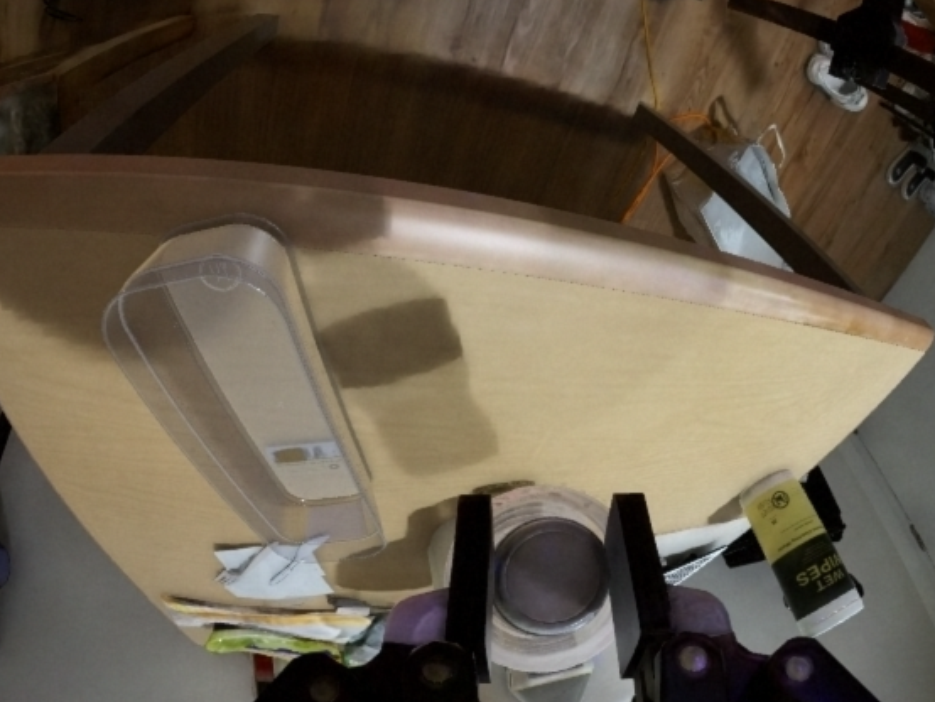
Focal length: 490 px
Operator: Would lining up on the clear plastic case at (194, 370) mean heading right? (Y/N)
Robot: N
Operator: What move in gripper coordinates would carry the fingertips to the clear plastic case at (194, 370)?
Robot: left: 172 millimeters, then down: 24 millimeters, then forward: 105 millimeters
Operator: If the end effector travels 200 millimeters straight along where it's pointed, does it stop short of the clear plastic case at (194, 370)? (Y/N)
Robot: N
